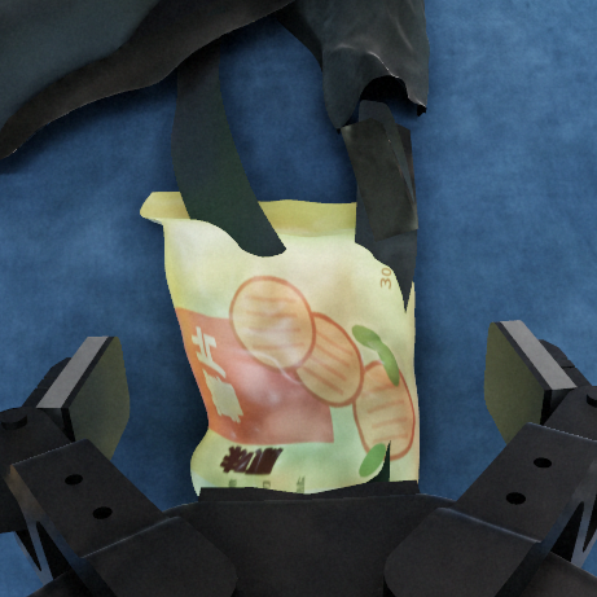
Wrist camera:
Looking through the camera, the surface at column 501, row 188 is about 22 centimeters away.
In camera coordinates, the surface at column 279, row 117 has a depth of 23 centimeters.
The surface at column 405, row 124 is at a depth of 23 centimeters.
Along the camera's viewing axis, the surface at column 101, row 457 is 9 centimeters out.
